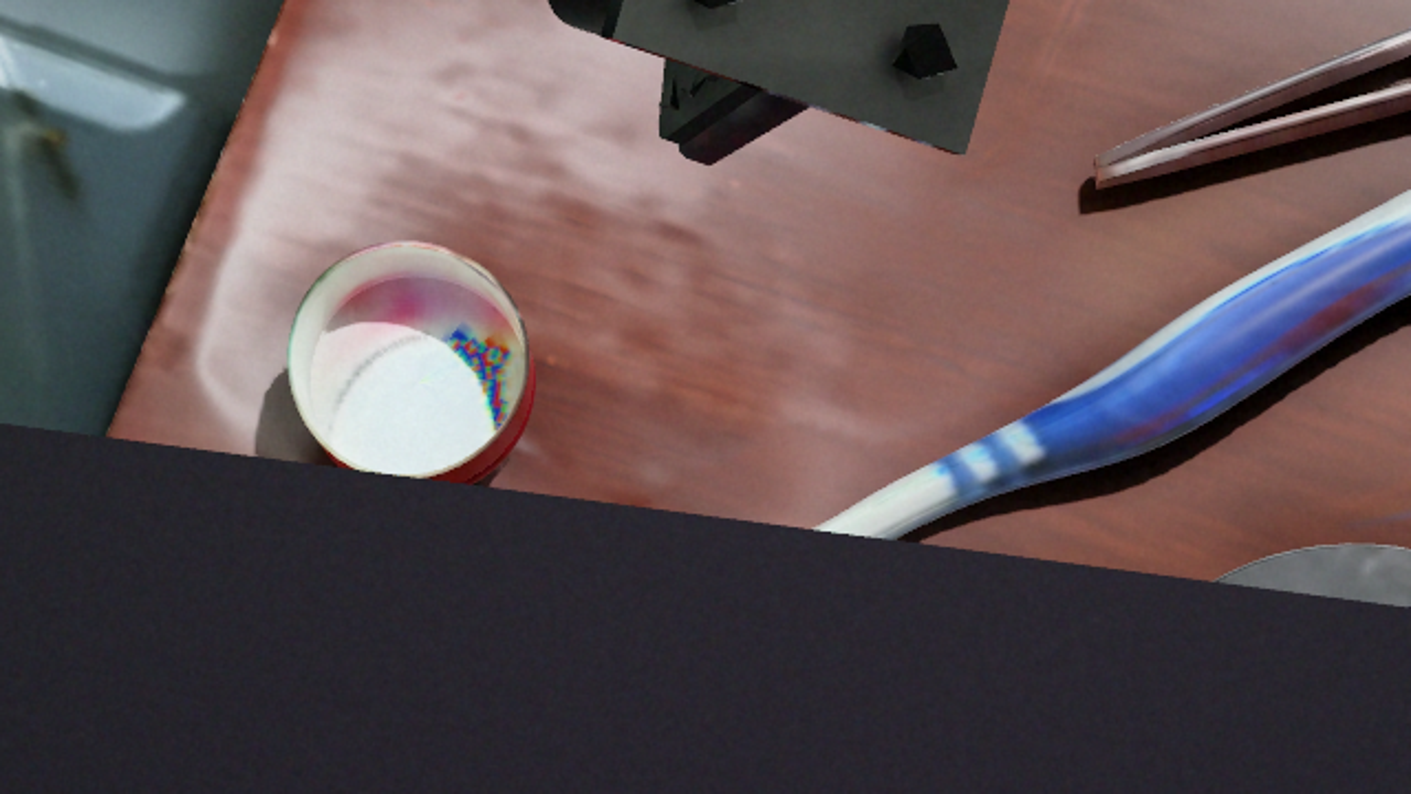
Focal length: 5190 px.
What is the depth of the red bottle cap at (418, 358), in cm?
67.0
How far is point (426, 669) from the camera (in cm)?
24.8
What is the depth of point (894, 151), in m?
0.667
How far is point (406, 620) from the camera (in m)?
0.248
